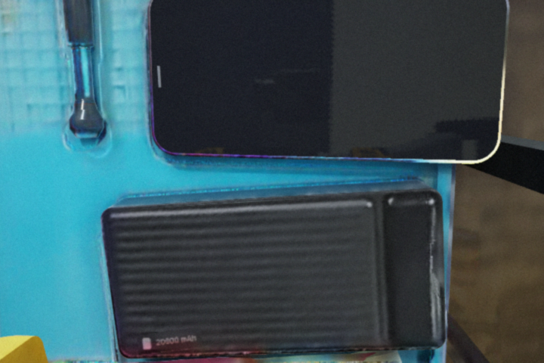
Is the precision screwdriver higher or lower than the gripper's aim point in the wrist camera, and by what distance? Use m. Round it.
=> 0.04 up
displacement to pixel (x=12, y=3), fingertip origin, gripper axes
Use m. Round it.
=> 0.12 left, 0.04 up, 0.15 forward
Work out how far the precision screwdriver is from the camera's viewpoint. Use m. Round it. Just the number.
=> 0.21
